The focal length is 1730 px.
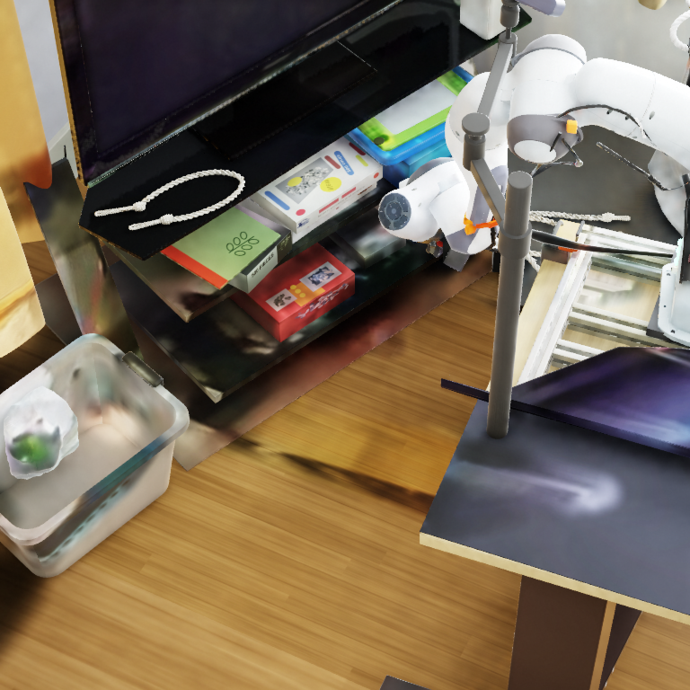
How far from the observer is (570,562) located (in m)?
2.754

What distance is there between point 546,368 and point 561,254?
274 millimetres

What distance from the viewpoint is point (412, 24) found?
3881 millimetres

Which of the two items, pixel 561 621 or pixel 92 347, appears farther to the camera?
pixel 92 347

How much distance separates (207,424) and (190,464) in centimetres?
11.2

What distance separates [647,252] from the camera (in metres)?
3.112

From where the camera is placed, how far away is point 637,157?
3733 millimetres

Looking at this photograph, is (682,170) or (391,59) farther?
(391,59)

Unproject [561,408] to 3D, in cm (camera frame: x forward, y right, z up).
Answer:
(288.0, 35.9, -10.5)

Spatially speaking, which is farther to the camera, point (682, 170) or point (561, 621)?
point (682, 170)

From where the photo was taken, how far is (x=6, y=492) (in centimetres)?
374.0

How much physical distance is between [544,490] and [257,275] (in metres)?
1.074

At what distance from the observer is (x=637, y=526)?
9.166 ft

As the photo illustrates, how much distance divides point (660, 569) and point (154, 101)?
141.4 cm

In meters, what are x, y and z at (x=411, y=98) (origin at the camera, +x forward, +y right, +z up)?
(3.907, 0.149, 0.555)

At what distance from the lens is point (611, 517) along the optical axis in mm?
2807

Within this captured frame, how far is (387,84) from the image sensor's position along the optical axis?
3756 millimetres
